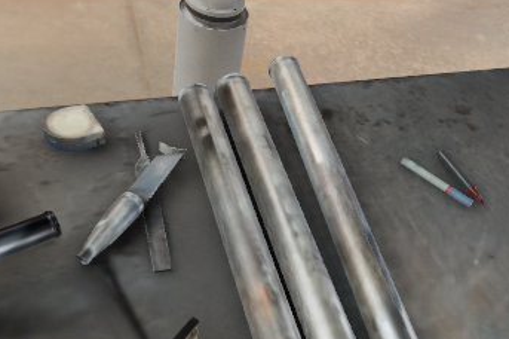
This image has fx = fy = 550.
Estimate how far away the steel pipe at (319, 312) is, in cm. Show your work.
Actual size ~ 5.4 cm
Edge pixels: (299, 321), (341, 304)
Size in pixels = sqrt((341 - 299)**2 + (321 - 304)**2) = 45 px
Depth = focal length * actual size / size in pixels = 550 * 5.4 / 45 = 66.0 cm
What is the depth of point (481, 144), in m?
1.02
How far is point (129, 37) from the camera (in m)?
2.41
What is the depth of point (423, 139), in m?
0.99
